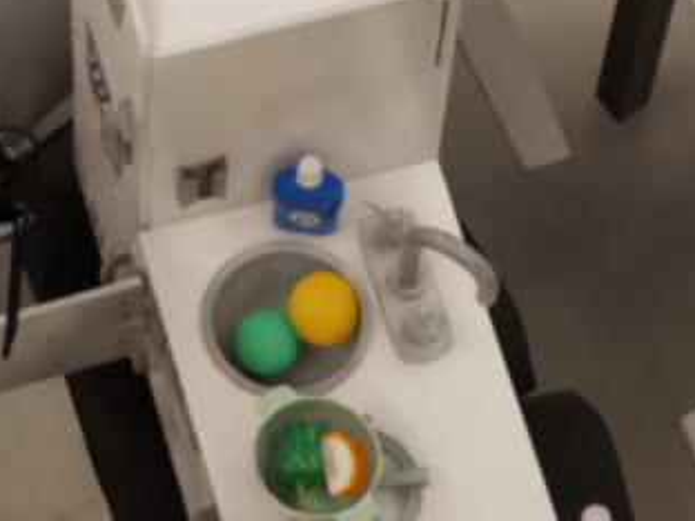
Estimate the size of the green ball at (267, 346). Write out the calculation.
Physical size ~ 6.3 cm
Edge pixels: (267, 310), (267, 376)
Apparent size = 376 - 310 = 66 px
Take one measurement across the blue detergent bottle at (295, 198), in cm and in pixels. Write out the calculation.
Physical size ~ 7.0 cm
Edge pixels: (269, 195), (342, 206)
Apparent size = sqrt((342 - 269)**2 + (206 - 195)**2) = 74 px
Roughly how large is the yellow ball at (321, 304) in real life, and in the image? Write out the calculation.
Physical size ~ 7.0 cm
Edge pixels: (321, 271), (321, 345)
Apparent size = 345 - 271 = 74 px
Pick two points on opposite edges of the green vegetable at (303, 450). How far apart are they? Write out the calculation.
Physical size ~ 6.5 cm
Edge pixels: (293, 489), (311, 421)
Apparent size = sqrt((311 - 293)**2 + (489 - 421)**2) = 70 px
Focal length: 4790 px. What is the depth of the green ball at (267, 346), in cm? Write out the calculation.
Distance = focal length * physical size / apparent size = 4790 * 6.3 / 66 = 457.2 cm
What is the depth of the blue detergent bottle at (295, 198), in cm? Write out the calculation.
Distance = focal length * physical size / apparent size = 4790 * 7.0 / 74 = 453.1 cm
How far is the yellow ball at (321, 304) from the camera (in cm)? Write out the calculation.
Distance = focal length * physical size / apparent size = 4790 * 7.0 / 74 = 453.1 cm
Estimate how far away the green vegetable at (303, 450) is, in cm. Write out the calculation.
Distance = focal length * physical size / apparent size = 4790 * 6.5 / 70 = 444.8 cm
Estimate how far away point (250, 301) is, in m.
4.606
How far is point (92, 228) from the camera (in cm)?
504.9
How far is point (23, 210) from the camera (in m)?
4.371
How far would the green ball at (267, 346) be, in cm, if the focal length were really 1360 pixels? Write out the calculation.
Distance = focal length * physical size / apparent size = 1360 * 6.3 / 66 = 129.8 cm
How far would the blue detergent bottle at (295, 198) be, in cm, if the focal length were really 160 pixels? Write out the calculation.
Distance = focal length * physical size / apparent size = 160 * 7.0 / 74 = 15.1 cm
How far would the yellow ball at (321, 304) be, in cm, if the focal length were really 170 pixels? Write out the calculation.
Distance = focal length * physical size / apparent size = 170 * 7.0 / 74 = 16.1 cm
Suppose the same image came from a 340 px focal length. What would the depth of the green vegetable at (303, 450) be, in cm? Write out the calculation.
Distance = focal length * physical size / apparent size = 340 * 6.5 / 70 = 31.6 cm
